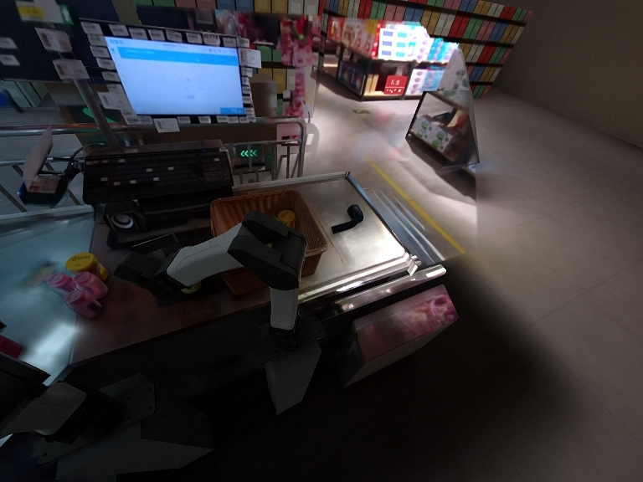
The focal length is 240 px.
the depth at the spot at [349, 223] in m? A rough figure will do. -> about 1.02 m
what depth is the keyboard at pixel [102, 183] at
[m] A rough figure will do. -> about 0.68 m
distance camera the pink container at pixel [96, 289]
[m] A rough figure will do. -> about 0.68 m
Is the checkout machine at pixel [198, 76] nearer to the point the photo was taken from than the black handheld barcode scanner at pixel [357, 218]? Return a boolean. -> true
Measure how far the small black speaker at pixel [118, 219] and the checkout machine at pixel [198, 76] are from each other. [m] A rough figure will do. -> about 0.51 m
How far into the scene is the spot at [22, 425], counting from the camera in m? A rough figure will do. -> about 0.31 m
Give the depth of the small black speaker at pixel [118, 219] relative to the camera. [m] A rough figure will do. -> about 0.78 m
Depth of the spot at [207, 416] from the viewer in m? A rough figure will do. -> about 1.15 m
